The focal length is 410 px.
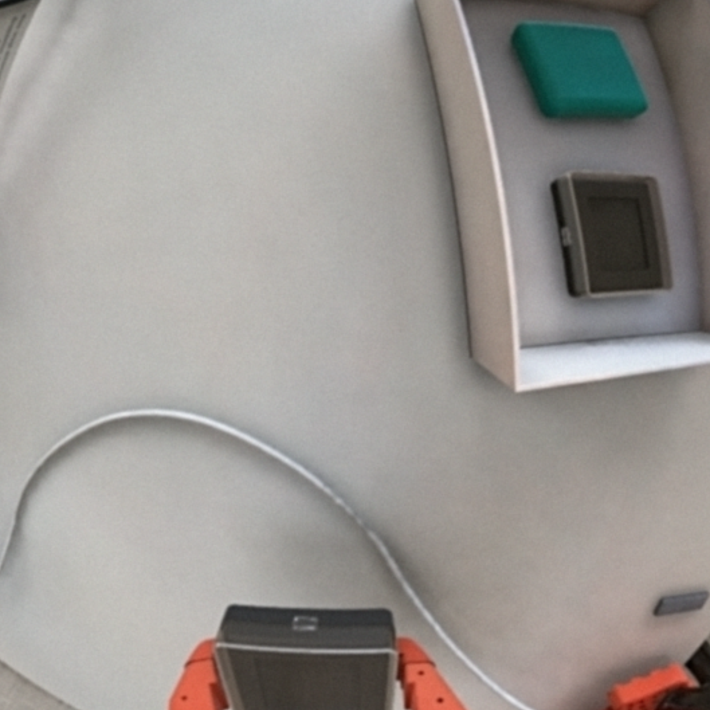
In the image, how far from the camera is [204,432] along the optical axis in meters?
0.157

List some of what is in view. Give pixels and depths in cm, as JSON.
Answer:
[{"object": "small black case", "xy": [324, 663], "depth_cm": 7.4}, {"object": "green block", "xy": [560, 58], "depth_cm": 11.0}]

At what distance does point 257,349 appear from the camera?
151mm

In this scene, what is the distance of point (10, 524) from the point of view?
175 millimetres

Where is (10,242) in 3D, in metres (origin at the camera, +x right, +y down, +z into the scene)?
(-0.174, -0.066, 0.150)

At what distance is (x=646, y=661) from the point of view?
163mm

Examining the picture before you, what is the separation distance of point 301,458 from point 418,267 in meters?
0.085

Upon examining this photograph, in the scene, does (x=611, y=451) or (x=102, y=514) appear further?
(x=102, y=514)

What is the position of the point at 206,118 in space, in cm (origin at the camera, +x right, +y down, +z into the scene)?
(-5.9, -9.8, 13.9)

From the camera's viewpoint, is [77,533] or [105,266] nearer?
[105,266]

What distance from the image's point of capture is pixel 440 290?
0.143m

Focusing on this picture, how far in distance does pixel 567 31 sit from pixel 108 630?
1.277 ft

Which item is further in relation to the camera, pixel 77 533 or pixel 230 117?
pixel 77 533

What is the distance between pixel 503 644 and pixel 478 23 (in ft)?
0.963

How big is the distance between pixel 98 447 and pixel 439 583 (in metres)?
0.172

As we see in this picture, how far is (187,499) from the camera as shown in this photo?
0.531ft

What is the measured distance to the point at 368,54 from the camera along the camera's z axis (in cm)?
13.2

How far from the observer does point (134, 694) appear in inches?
7.56
